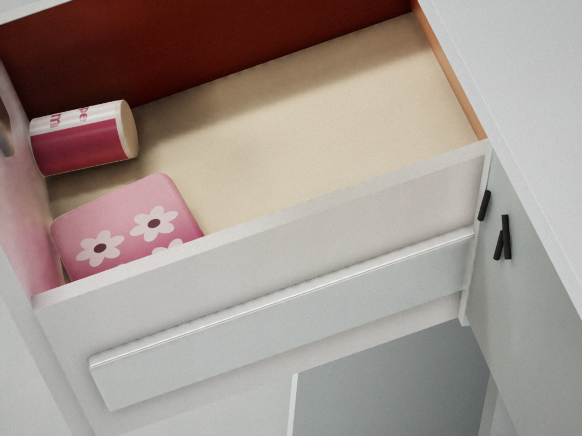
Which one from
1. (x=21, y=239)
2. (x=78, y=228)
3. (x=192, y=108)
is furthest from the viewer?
(x=192, y=108)

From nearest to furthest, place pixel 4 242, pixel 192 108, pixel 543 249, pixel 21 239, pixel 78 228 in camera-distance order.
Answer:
pixel 543 249 < pixel 4 242 < pixel 21 239 < pixel 78 228 < pixel 192 108

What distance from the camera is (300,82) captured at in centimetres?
121.3

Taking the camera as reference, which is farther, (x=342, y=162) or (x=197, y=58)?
(x=197, y=58)

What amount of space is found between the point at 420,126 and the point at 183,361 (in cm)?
25.6

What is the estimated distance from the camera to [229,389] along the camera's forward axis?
1.025 m

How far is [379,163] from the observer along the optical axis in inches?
44.46

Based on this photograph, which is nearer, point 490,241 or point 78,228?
point 490,241

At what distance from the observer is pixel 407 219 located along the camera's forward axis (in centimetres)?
97.4

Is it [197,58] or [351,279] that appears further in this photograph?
[197,58]

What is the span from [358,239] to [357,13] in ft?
0.983

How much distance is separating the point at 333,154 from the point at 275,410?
497 millimetres

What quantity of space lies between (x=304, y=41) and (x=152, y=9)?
0.373ft

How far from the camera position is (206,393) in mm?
1023

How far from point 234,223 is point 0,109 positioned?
16.9 cm

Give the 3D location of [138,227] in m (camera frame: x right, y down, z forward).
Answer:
(-0.095, 0.006, 1.098)

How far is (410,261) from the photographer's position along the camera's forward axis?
979 mm

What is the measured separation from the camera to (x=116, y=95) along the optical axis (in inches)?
48.42

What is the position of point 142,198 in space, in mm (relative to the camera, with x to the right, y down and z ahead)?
(-94, -12, 1119)

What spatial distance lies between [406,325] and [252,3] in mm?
293

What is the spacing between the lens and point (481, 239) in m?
0.968

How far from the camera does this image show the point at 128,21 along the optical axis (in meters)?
1.194

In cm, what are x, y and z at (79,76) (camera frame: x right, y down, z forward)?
(-14.5, -9.7, 121.3)
